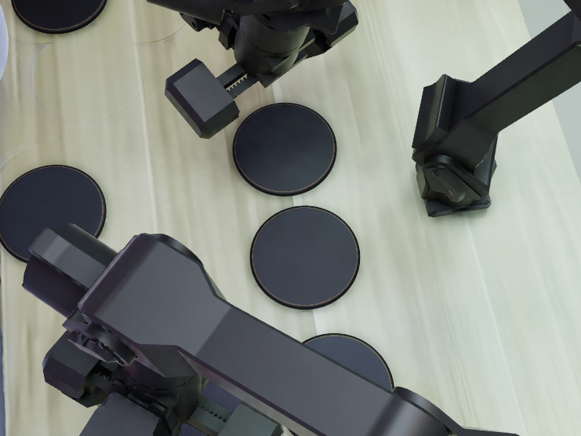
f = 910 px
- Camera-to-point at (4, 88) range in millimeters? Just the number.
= 996
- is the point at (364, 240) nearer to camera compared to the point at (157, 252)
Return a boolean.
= False
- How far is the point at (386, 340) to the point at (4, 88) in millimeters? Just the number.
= 495
